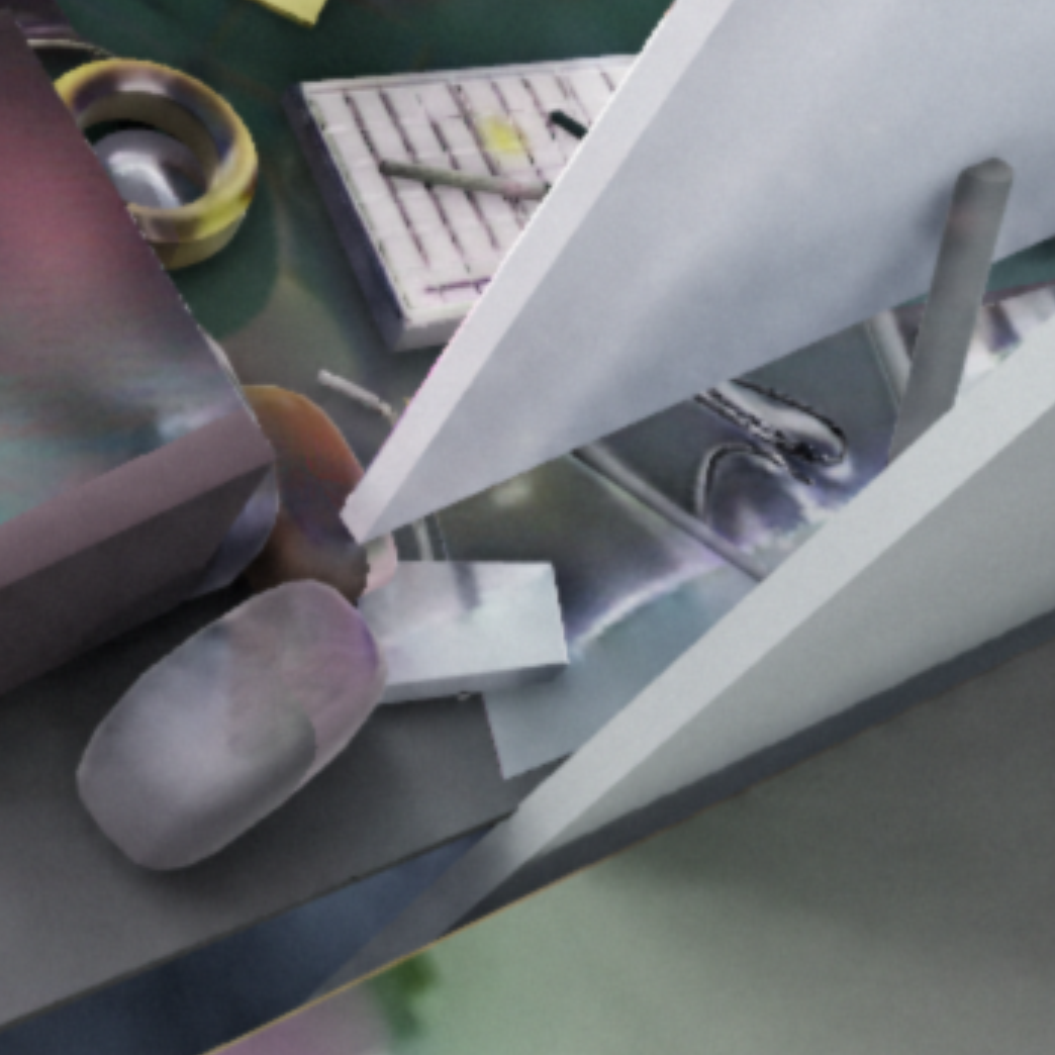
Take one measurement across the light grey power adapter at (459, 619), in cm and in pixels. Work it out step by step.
True span ≈ 5.6 cm
Edges: (452, 560), (469, 691)
Apparent span = √((469 - 452)² + (691 - 560)²) = 132 px
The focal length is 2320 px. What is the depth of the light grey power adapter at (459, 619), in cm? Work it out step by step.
Depth = focal length · true span / apparent span = 2320 · 5.6 / 132 = 98.4 cm
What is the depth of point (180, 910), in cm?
87.2
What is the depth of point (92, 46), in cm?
104.8
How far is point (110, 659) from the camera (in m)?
0.910
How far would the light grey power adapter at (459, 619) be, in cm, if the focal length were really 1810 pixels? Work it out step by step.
Depth = focal length · true span / apparent span = 1810 · 5.6 / 132 = 76.8 cm
